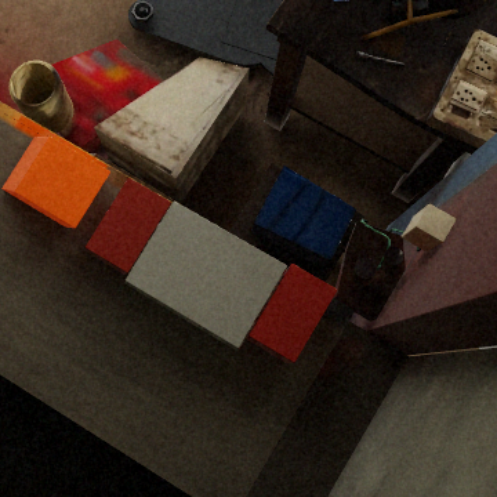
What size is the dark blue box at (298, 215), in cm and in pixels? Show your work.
Physical size ≈ 18.2 cm
Endpoints: (266, 198), (342, 238)
Apparent size = √((342 − 266)² + (238 − 198)²) = 86 px
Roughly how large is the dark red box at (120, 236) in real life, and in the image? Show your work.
Physical size ≈ 15.6 cm
Endpoints: (105, 262), (150, 189)
Apparent size = √((150 − 105)² + (262 − 189)²) = 86 px
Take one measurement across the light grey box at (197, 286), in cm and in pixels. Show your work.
Physical size ≈ 17.5 cm
Endpoints: (180, 317), (230, 233)
Apparent size = √((230 − 180)² + (317 − 233)²) = 98 px
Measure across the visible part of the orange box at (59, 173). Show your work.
Physical size ≈ 13.9 cm
Endpoints: (37, 211), (74, 150)
Apparent size = √((74 − 37)² + (211 − 150)²) = 71 px
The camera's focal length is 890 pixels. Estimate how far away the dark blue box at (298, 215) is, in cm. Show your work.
Distance from the camera = focal length × physical size ÷ apparent size = 890 × 18.2 ÷ 86 = 188.3 cm
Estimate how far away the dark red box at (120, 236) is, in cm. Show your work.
Distance from the camera = focal length × physical size ÷ apparent size = 890 × 15.6 ÷ 86 = 161.4 cm
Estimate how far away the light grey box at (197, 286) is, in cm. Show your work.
Distance from the camera = focal length × physical size ÷ apparent size = 890 × 17.5 ÷ 98 = 158.9 cm
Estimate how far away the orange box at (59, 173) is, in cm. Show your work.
Distance from the camera = focal length × physical size ÷ apparent size = 890 × 13.9 ÷ 71 = 174.2 cm
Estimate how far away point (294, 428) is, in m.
1.63
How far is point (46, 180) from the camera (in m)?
1.61
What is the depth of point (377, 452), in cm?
143.2
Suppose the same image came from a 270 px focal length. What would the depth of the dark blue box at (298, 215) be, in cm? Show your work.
Distance from the camera = focal length × physical size ÷ apparent size = 270 × 18.2 ÷ 86 = 57.1 cm
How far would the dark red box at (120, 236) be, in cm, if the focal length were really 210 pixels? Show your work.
Distance from the camera = focal length × physical size ÷ apparent size = 210 × 15.6 ÷ 86 = 38.1 cm
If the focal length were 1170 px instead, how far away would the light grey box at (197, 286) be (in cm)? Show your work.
Distance from the camera = focal length × physical size ÷ apparent size = 1170 × 17.5 ÷ 98 = 208.9 cm
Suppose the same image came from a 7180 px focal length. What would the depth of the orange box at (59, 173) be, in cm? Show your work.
Distance from the camera = focal length × physical size ÷ apparent size = 7180 × 13.9 ÷ 71 = 1405.7 cm
